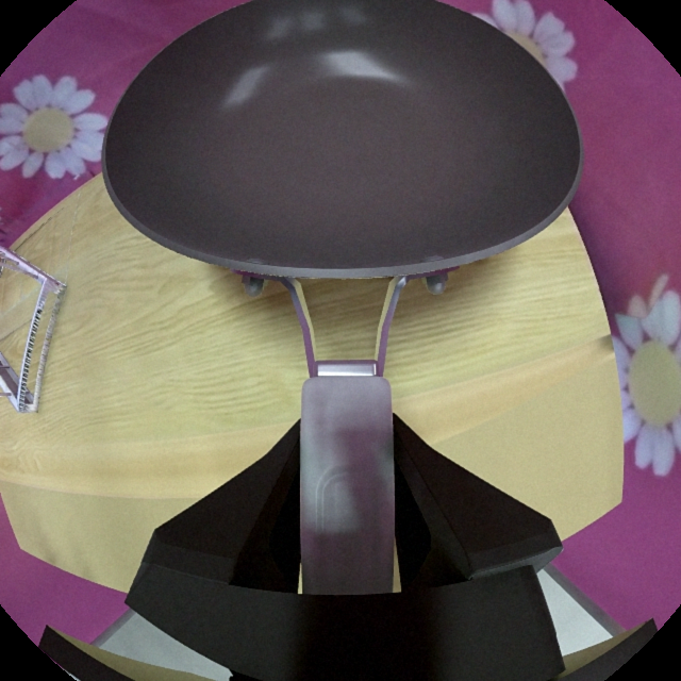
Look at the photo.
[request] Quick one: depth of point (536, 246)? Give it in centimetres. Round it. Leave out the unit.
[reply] 25
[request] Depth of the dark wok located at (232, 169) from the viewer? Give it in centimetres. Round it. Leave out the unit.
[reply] 20
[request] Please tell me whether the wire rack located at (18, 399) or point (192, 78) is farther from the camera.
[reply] wire rack located at (18, 399)
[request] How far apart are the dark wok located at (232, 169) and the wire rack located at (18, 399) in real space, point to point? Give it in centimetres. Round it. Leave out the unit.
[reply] 40
